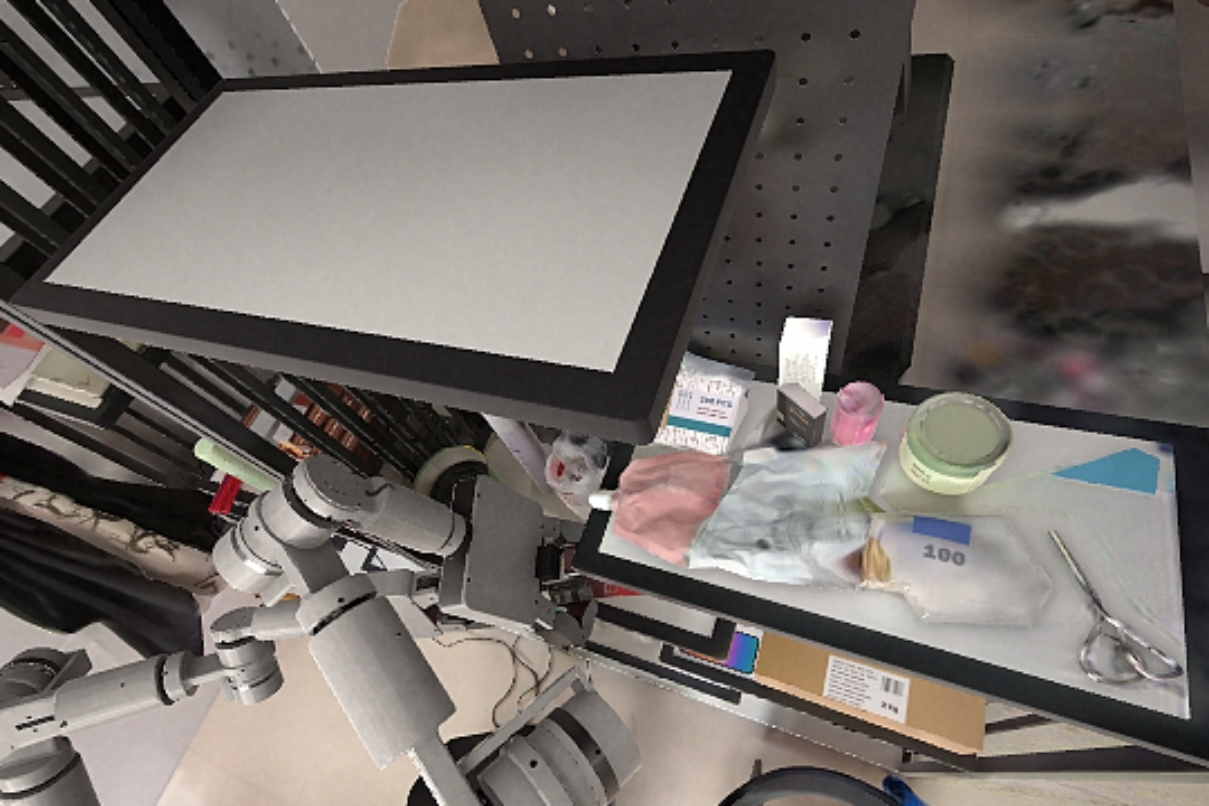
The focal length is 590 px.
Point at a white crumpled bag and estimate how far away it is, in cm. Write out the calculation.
Pixel: (773, 502)
Opposite edges: (723, 498), (872, 515)
Span in the image = sqrt((872 - 723)^2 + (515 - 498)^2) = 150 px
Real span: about 14.4 cm
Distance from the camera = focal length * real span / span in the image = 590 * 14.4 / 150 = 56.6 cm
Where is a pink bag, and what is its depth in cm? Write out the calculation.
Pixel: (675, 498)
Opposite edges: (641, 548), (688, 450)
Span in the image = sqrt((688 - 641)^2 + (548 - 450)^2) = 109 px
Real span: about 12.3 cm
Distance from the camera = focal length * real span / span in the image = 590 * 12.3 / 109 = 66.6 cm
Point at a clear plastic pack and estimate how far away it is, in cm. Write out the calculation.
Pixel: (966, 558)
Opposite edges: (954, 622), (958, 515)
Span in the image = sqrt((958 - 954)^2 + (622 - 515)^2) = 107 px
Real span: about 9.5 cm
Distance from the camera = focal length * real span / span in the image = 590 * 9.5 / 107 = 52.4 cm
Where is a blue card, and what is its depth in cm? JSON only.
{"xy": [1136, 462], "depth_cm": 54.5}
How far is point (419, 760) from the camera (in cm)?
45.6
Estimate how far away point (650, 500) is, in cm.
63.1
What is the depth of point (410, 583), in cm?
78.6
